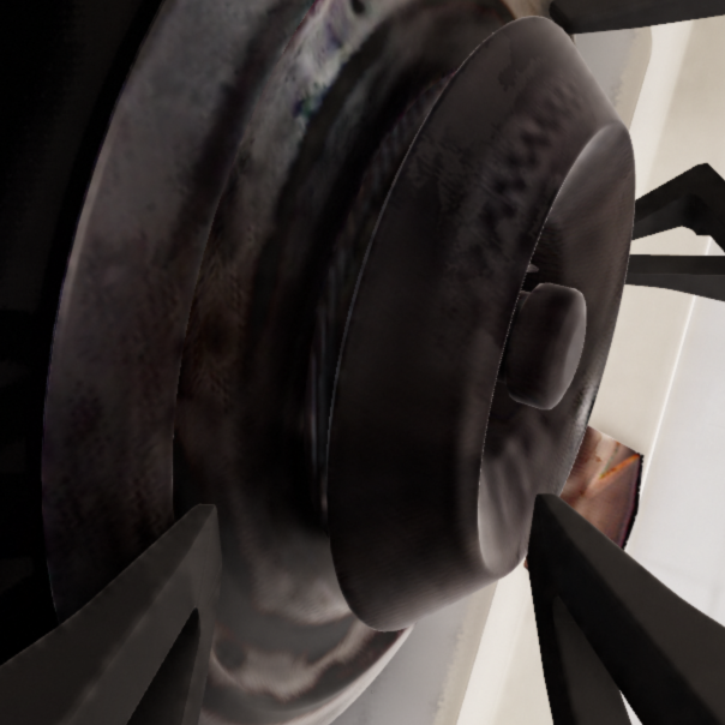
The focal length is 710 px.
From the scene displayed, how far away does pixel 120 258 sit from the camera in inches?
3.34

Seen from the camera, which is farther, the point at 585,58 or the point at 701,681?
the point at 585,58

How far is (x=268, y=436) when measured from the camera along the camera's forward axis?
122 mm

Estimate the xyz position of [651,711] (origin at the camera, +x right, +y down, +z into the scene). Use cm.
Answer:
(2.8, 3.3, 7.0)

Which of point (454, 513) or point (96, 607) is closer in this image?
point (96, 607)

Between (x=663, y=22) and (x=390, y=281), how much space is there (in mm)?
115

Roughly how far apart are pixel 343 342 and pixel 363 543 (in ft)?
0.119

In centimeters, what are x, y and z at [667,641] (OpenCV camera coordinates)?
(2.9, 2.6, 6.9)

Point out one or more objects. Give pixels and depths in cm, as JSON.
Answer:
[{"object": "burner cap", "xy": [444, 477], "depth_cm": 11.8}]

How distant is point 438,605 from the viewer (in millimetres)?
151

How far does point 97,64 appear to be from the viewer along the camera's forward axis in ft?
0.257

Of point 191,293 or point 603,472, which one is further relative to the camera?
point 603,472

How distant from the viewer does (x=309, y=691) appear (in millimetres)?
164

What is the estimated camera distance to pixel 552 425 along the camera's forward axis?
193 millimetres

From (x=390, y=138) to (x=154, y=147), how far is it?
0.052m

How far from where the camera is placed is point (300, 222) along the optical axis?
0.369 feet

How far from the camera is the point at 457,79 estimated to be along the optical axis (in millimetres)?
111
